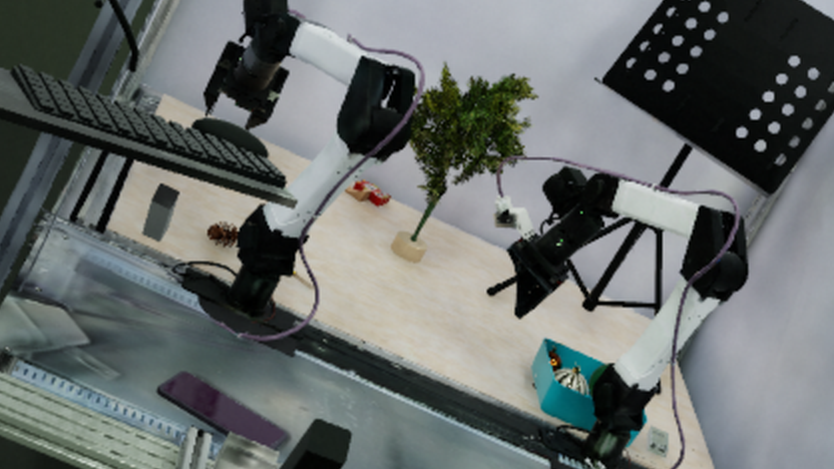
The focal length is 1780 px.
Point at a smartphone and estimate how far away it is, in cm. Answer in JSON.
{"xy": [176, 392], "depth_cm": 233.7}
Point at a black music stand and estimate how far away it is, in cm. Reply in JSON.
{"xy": [763, 36], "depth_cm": 326.4}
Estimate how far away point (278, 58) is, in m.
2.762
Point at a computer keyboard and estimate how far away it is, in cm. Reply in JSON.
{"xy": [192, 142], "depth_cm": 210.7}
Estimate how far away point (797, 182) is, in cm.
350.6
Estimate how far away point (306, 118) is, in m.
3.441
